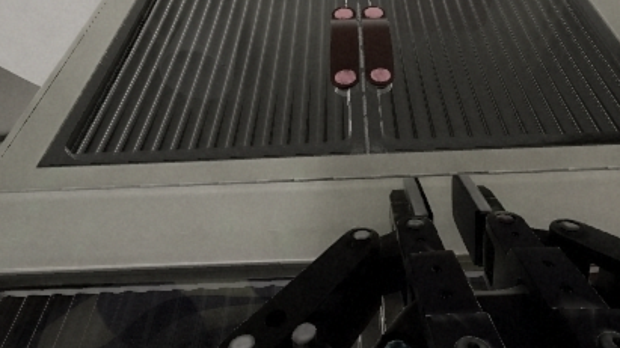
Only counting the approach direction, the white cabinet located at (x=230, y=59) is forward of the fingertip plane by 14.2 cm.
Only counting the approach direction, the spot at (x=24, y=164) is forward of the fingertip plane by 5.5 cm.
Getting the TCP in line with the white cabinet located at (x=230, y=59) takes 13.1 cm left and 5.0 cm up.
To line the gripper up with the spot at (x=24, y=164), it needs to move 23.0 cm left.
